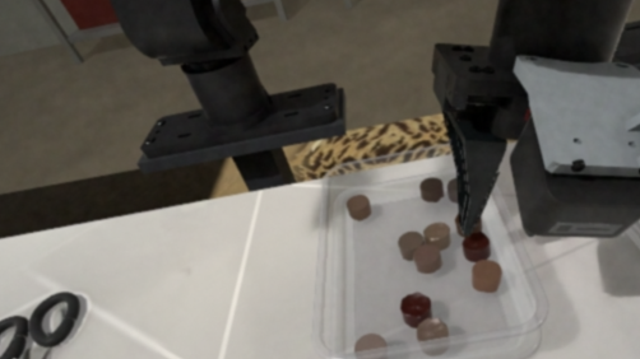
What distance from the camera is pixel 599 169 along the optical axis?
0.128 m

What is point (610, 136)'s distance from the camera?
134mm

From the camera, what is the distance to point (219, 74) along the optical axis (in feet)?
1.365

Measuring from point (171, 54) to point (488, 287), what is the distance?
0.321 m

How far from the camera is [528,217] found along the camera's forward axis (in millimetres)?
143

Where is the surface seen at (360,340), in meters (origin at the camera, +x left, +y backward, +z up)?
(-0.024, -0.217, -0.088)

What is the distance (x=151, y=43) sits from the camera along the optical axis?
39.1cm

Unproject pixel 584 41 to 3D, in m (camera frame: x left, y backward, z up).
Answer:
(-0.112, -0.170, 0.057)

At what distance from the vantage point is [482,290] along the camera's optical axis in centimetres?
22.9

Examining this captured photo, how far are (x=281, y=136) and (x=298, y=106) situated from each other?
0.040 m

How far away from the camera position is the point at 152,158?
467 mm

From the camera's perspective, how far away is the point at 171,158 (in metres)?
0.459

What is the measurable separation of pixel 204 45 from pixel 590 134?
31.7 centimetres

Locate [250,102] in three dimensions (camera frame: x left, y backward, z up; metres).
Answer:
(0.058, -0.438, 0.067)

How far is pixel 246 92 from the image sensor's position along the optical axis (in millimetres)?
433
